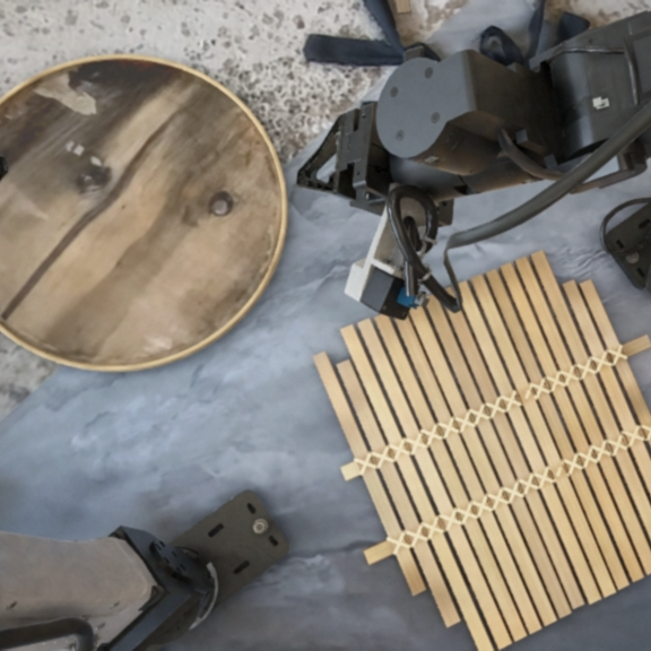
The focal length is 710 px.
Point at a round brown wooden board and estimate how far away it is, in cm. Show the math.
Location: (184, 200)
Edges: (90, 370), (150, 56)
Apparent span = sqrt((150 - 90)**2 + (370 - 56)**2) = 320 px
Actual span ~ 30.8 cm
Depth = focal length * actual span / apparent span = 710 * 30.8 / 320 = 68.3 cm
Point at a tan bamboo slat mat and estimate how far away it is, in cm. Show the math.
Location: (434, 579)
Edges: (375, 506), (645, 400)
Apparent span = sqrt((645 - 375)**2 + (506 - 400)**2) = 290 px
Actual span ~ 28.4 cm
Depth = focal length * actual span / apparent span = 710 * 28.4 / 290 = 69.5 cm
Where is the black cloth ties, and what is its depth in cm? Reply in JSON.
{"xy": [384, 50], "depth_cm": 72.8}
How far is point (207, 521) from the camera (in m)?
0.629
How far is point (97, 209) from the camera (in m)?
0.662
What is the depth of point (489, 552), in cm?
66.0
